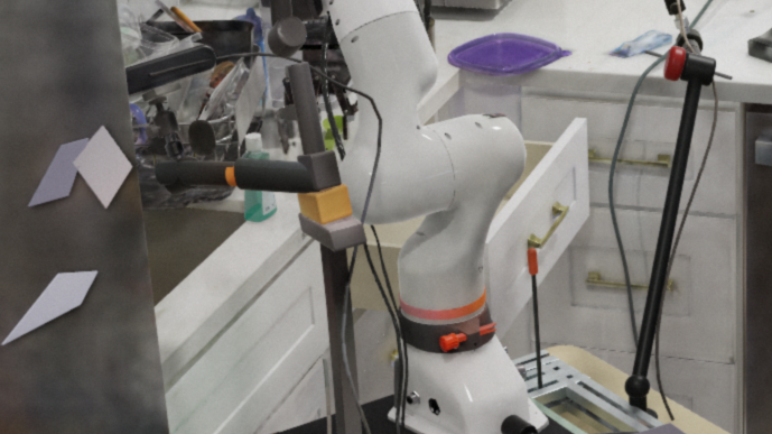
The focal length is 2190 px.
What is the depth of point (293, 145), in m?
3.278
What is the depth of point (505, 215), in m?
3.290
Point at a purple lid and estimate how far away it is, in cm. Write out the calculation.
Position in the image: (528, 48)
Edges: (448, 54), (571, 54)
Apparent size = 571 - 448 = 123 px
Physical size: about 21.0 cm
Distance from the camera = focal length * physical size / apparent size = 2190 * 21.0 / 123 = 373.9 cm
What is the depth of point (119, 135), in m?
2.207
